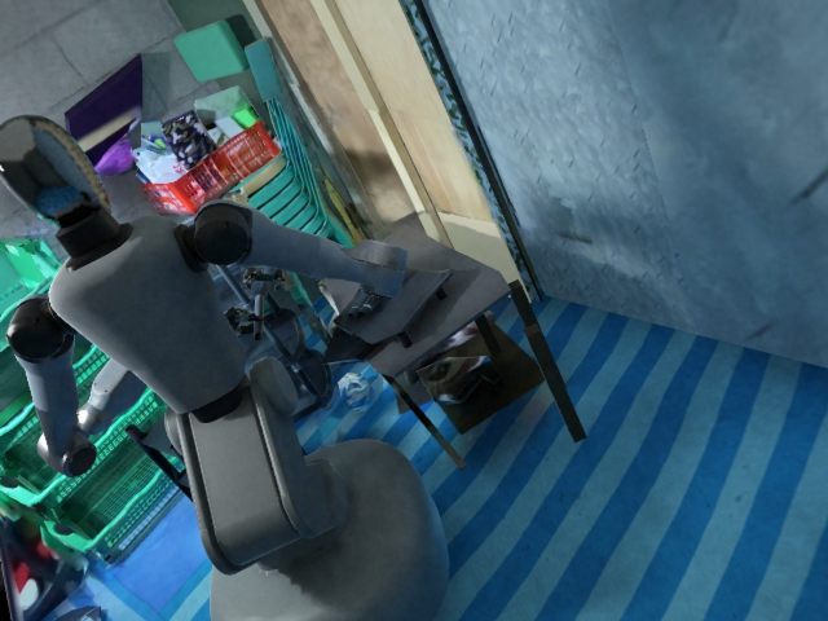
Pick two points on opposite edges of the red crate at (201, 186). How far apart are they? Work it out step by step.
True size ≈ 49.4 cm
Edge pixels: (155, 209), (272, 132)
Size in pixels = √((272 − 155)² + (209 − 132)²) = 140 px
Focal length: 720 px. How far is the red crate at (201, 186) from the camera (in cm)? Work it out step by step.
Distance from the camera = focal length × true size / size in pixels = 720 × 49.4 / 140 = 254.1 cm
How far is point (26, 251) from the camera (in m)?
2.100
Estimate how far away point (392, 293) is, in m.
1.531
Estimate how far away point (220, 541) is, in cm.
144.0
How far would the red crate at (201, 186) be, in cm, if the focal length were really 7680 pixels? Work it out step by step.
Distance from the camera = focal length × true size / size in pixels = 7680 × 49.4 / 140 = 2709.9 cm
